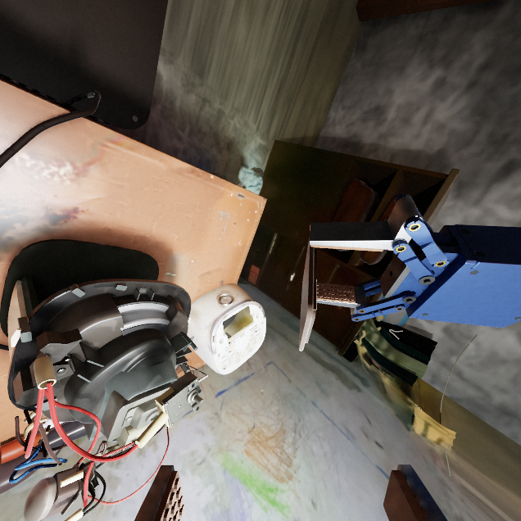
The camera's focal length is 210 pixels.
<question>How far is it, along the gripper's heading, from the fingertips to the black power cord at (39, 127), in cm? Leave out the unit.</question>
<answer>21.1</answer>
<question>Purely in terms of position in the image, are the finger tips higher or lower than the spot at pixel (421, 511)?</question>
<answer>higher</answer>
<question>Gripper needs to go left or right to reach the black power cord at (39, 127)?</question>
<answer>left</answer>
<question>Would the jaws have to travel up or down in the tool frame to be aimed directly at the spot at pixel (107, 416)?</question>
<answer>down</answer>
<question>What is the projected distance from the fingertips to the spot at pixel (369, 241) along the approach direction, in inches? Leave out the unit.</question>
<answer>3.3</answer>
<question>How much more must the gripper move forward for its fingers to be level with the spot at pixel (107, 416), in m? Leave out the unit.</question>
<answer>0.105</answer>
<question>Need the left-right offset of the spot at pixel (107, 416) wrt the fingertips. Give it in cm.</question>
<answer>left by 17.5</answer>
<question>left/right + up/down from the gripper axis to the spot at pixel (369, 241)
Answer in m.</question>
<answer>right by 0.066, up by 0.080</answer>
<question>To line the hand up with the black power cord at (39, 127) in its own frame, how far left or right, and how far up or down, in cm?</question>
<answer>left by 26.6, up by 19.6</answer>
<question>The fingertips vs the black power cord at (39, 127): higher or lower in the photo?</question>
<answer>lower</answer>
